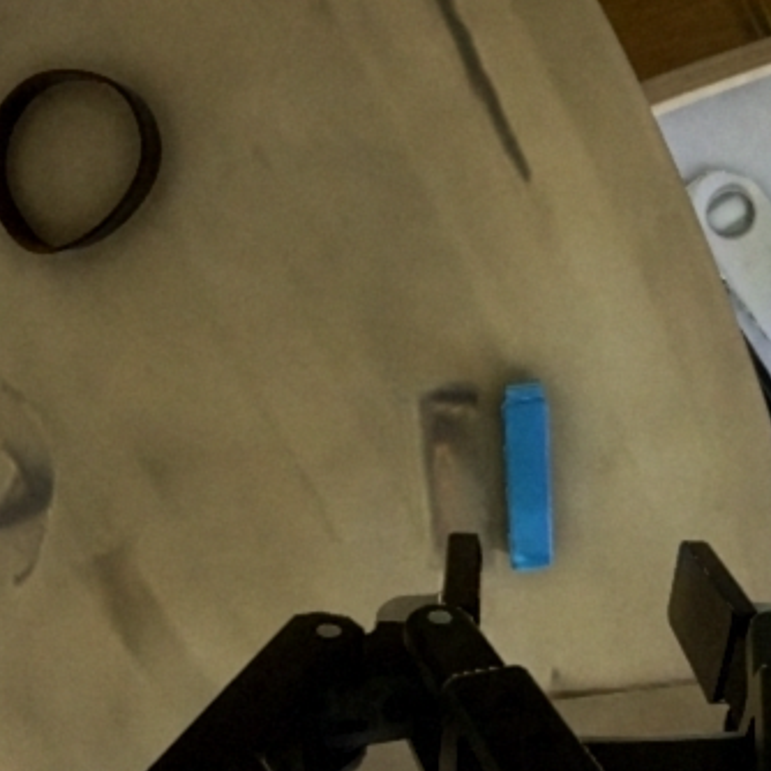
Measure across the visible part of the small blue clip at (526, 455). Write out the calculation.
Actual size ≈ 5.7 cm
Endpoints: (524, 380), (530, 570)
Apparent size = √((530 − 524)² + (570 − 380)²) = 190 px
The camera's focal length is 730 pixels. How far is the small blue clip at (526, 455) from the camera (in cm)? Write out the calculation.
Depth = focal length × actual size ÷ apparent size = 730 × 5.7 ÷ 190 = 21.9 cm
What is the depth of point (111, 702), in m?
0.248
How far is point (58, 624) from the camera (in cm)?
23.7
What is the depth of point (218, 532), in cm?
22.5
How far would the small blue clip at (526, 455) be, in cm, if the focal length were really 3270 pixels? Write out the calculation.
Depth = focal length × actual size ÷ apparent size = 3270 × 5.7 ÷ 190 = 98.1 cm
